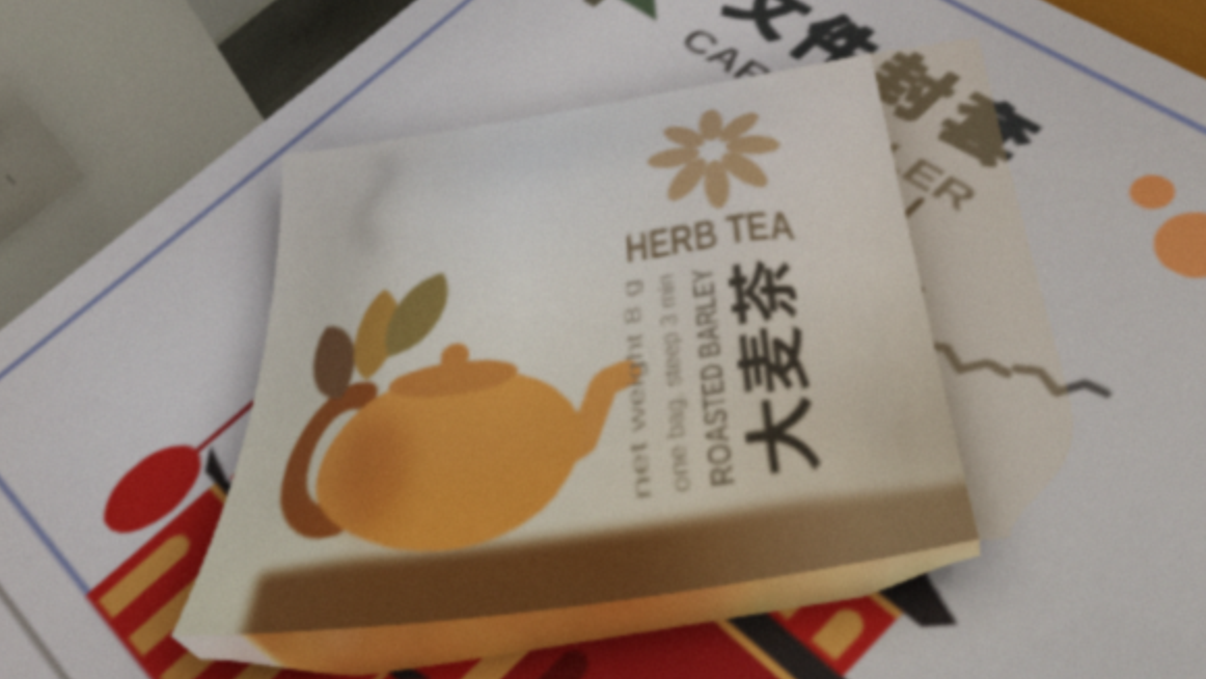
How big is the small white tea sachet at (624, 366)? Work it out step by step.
True size ≈ 11.0 cm
Endpoints: (244, 432), (1041, 294)
Apparent size = √((1041 - 244)² + (432 - 294)²) = 809 px
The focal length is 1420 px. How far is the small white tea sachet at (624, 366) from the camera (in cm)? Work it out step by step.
Depth = focal length × true size / apparent size = 1420 × 11.0 / 809 = 19.3 cm
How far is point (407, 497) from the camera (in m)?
0.179
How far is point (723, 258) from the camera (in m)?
0.195
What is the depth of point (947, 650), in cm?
17.0
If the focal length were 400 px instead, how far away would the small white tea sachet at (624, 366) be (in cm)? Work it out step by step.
Depth = focal length × true size / apparent size = 400 × 11.0 / 809 = 5.4 cm
